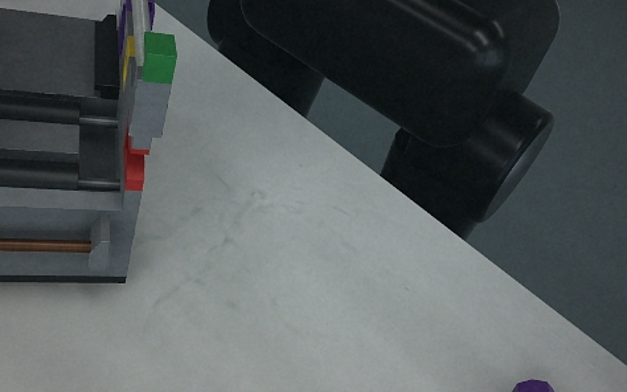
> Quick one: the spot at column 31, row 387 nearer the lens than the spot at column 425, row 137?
yes
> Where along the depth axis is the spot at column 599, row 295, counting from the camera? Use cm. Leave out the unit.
165.4
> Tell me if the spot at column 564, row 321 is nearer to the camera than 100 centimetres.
yes
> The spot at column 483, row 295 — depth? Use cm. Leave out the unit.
44.3
